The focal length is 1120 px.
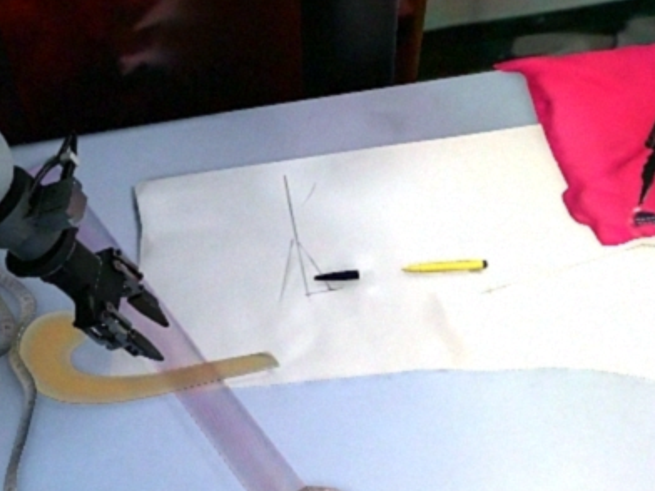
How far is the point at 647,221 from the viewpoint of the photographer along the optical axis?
4.380ft

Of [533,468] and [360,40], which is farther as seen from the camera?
[360,40]

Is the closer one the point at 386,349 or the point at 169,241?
the point at 386,349

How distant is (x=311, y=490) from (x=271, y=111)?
541 mm

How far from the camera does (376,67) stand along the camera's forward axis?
150.6 cm

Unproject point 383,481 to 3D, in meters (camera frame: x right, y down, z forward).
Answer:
(0.057, 0.242, 1.139)

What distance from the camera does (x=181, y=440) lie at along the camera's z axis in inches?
45.95

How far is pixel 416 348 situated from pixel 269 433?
0.627 feet

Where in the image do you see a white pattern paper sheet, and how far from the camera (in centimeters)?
[269, 217], 134.6 centimeters

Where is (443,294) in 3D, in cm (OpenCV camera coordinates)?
(13.2, 5.6, 127.8)

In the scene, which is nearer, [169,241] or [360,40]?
[169,241]

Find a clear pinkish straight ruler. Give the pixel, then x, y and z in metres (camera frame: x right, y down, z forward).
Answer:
(224,406), at (-0.110, 0.173, 1.188)

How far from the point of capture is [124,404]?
119.3 centimetres

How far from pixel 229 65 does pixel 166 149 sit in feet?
1.941

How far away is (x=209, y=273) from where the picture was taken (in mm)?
1297

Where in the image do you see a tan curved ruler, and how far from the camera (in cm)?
[52, 351], 123.0 cm

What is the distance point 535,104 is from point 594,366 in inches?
15.39

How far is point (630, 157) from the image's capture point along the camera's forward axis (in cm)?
139.0

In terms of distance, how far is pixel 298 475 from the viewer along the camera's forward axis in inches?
45.00

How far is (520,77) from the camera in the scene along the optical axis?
4.888ft
